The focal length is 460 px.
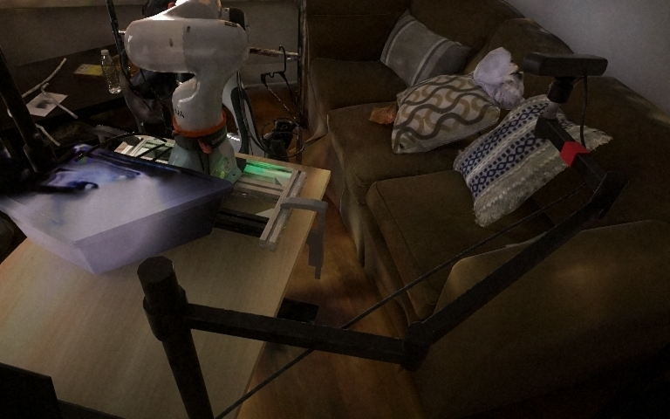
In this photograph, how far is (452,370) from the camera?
4.435ft

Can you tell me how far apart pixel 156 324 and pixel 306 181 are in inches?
32.77

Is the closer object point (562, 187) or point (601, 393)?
point (562, 187)

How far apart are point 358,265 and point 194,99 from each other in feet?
4.143

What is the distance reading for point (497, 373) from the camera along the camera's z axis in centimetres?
128.6

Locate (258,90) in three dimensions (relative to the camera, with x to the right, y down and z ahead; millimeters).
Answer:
(-526, -820, 3155)

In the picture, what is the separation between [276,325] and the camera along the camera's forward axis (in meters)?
0.483

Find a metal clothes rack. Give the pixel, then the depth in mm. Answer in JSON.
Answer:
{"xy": [300, 78], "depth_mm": 1702}

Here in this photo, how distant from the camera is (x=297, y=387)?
1.666 metres

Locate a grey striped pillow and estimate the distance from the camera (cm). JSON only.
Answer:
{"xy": [403, 47], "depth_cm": 244.5}

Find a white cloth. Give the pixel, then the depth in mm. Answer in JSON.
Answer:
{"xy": [495, 76], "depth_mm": 1842}

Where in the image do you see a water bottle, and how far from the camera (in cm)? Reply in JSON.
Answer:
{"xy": [115, 84], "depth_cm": 212.3}

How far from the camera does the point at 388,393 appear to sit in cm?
167.9

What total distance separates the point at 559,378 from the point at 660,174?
0.762 metres

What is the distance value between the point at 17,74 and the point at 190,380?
7.512 ft

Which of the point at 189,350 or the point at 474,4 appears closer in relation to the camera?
the point at 189,350

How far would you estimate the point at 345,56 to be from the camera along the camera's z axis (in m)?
2.643

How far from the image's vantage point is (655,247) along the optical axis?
127.7 cm

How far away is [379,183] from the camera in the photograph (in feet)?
5.903

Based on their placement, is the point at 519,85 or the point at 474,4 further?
the point at 474,4

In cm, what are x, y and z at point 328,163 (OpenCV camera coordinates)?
(-3.3, -23.1, 230.8)

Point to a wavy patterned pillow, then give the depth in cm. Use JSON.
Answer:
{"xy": [439, 120], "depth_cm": 185.3}
